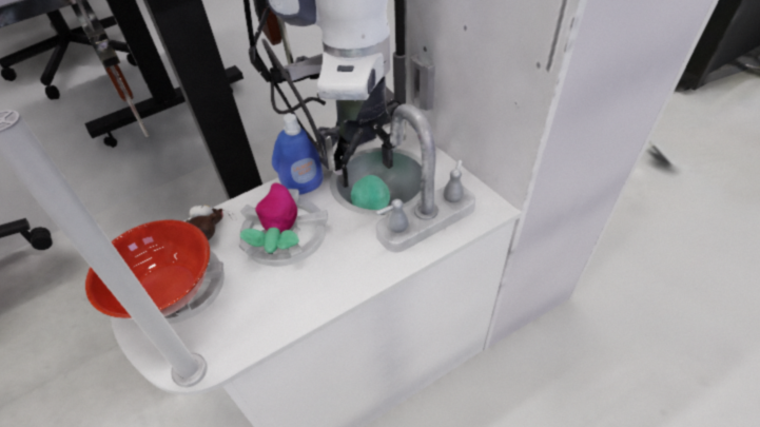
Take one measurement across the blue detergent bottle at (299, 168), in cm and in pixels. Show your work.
Real size ≈ 10.8 cm
Opposite edges: (282, 130), (310, 191)
Apparent size = sqrt((310 - 282)^2 + (191 - 130)^2) = 67 px
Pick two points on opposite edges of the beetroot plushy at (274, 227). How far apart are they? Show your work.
Real size ≈ 8.5 cm
Opposite edges: (263, 247), (292, 198)
Apparent size = sqrt((292 - 263)^2 + (247 - 198)^2) = 57 px
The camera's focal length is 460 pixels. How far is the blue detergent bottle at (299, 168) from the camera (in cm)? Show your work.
Distance from the camera = focal length * real size / apparent size = 460 * 10.8 / 67 = 74.1 cm
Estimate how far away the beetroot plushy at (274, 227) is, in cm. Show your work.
Distance from the camera = focal length * real size / apparent size = 460 * 8.5 / 57 = 68.6 cm
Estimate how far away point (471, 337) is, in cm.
93.2
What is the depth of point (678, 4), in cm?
53.3
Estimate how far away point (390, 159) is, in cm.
74.8
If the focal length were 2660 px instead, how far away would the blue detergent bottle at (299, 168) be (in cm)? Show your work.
Distance from the camera = focal length * real size / apparent size = 2660 * 10.8 / 67 = 428.8 cm
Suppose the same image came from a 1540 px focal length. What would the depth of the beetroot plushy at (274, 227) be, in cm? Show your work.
Distance from the camera = focal length * real size / apparent size = 1540 * 8.5 / 57 = 229.6 cm
